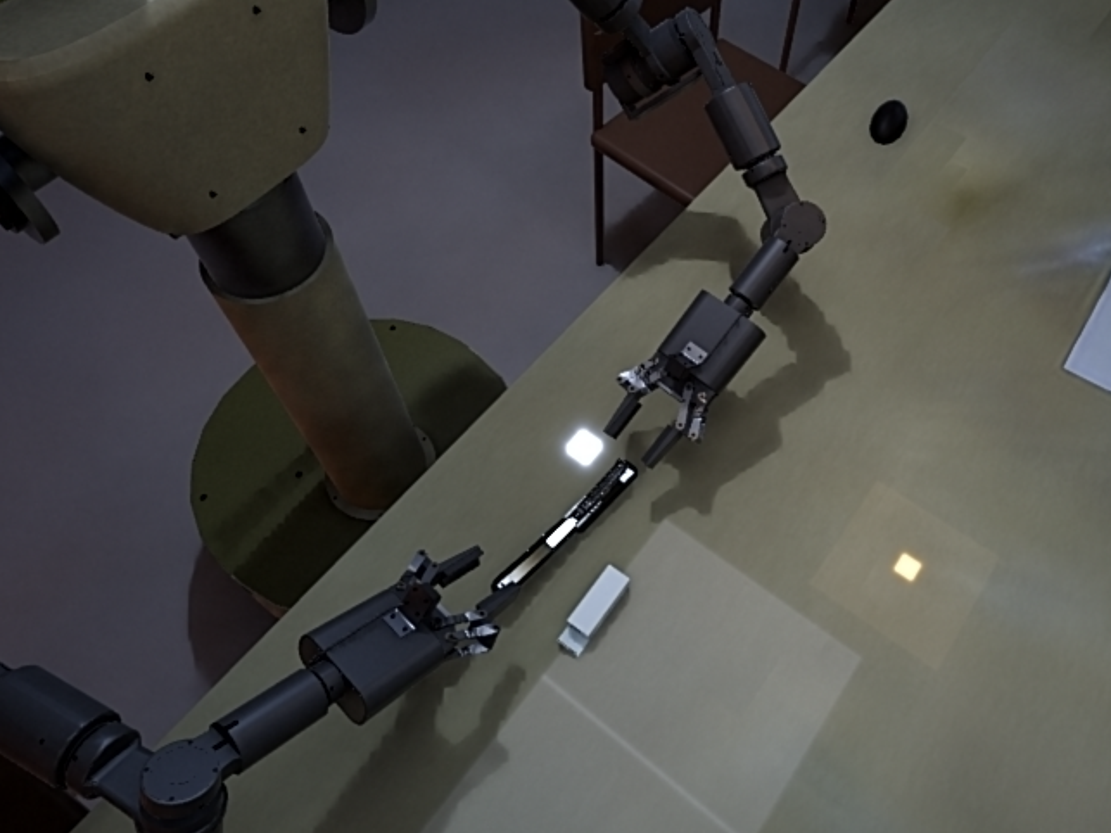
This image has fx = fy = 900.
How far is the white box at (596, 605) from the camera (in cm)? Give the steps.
True size ~ 10.1 cm
Edges: (565, 648), (620, 573)
Size in pixels = sqrt((620 - 565)**2 + (648 - 573)**2) = 93 px
Depth = focal length * true size / size in pixels = 900 * 10.1 / 93 = 97.7 cm
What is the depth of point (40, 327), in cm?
216.4
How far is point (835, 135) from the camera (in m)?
1.462
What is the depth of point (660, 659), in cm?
99.7
